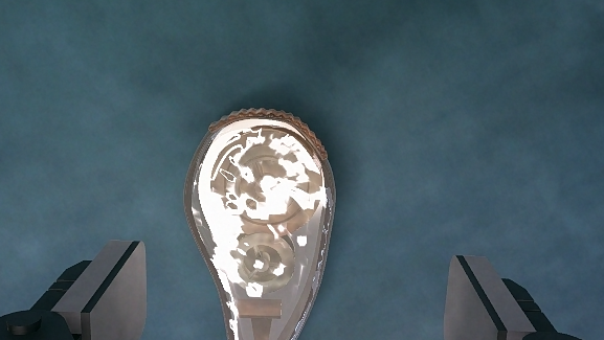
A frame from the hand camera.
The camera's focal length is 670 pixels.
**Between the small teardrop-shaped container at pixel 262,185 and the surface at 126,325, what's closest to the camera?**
The surface at 126,325

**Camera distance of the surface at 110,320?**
12 centimetres

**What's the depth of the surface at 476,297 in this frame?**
13 centimetres

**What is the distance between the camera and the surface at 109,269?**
13 centimetres

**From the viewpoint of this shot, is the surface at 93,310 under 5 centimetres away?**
No

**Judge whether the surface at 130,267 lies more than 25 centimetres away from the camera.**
No

